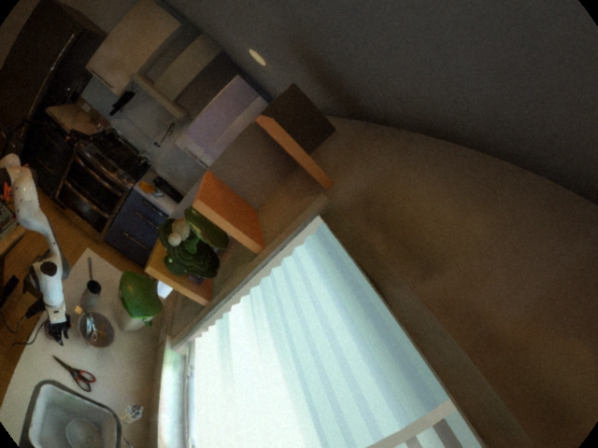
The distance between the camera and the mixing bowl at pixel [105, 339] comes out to 83.0 centimetres.
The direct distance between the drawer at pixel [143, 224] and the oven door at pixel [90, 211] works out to 63.2 centimetres.
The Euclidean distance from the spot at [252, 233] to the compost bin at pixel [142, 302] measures 66.8 centimetres.
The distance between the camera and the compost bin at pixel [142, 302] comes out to 97.9 centimetres.
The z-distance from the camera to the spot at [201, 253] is 98.2 centimetres.
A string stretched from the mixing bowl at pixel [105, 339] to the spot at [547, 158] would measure 163.2 centimetres.
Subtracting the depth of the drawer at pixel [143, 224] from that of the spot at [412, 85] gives -171.6 centimetres.
